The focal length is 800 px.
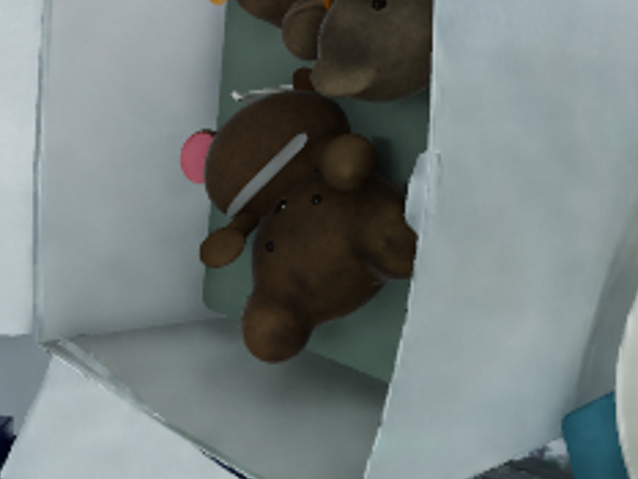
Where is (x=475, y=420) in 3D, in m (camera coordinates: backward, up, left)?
(-0.174, -0.041, -0.035)

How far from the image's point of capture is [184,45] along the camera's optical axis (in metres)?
0.26

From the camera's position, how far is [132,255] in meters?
0.25

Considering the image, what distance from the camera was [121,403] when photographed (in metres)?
0.21

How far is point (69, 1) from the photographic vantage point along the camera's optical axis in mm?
228

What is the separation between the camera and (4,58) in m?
0.23

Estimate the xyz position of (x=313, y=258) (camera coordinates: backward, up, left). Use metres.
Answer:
(-0.197, -0.006, 0.001)

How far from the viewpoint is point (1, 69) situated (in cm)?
22.8

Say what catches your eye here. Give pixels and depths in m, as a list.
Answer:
- brown plush toy [305,236]: 0.198 m

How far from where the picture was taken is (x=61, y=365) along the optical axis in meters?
0.23

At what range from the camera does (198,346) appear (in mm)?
249
